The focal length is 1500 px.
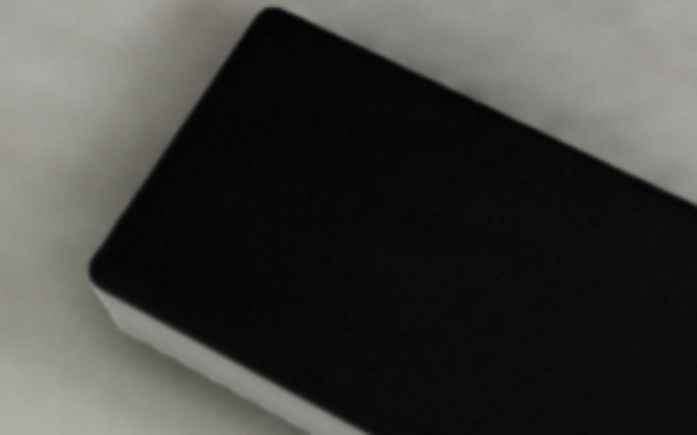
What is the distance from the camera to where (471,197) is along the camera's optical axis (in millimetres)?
262

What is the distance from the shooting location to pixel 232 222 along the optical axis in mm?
264

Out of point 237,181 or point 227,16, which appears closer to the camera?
point 237,181

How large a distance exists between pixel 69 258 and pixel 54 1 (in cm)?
6.0

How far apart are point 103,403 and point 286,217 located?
2.13 inches

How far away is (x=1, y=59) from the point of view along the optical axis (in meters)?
0.316

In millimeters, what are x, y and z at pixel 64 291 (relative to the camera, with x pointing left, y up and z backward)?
(55, -14, -294)

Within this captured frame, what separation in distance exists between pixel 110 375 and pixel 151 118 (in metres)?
0.055

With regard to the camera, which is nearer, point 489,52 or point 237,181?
point 237,181

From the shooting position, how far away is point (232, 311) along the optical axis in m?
0.257

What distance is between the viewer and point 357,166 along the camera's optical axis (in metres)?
0.266

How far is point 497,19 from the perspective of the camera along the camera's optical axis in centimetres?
31.1

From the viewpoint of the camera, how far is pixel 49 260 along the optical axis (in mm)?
297

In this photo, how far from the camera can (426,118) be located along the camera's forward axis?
269 mm

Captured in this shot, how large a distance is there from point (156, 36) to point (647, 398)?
132 millimetres

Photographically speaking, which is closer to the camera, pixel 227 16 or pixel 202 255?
pixel 202 255

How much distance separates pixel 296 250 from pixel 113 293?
33 mm

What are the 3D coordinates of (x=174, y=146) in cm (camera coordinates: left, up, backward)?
(3.1, 1.3, -27.1)

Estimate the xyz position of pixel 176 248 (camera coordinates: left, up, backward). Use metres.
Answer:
(0.030, -0.005, -0.263)

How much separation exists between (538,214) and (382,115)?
0.034m

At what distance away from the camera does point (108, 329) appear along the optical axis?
29.0 cm
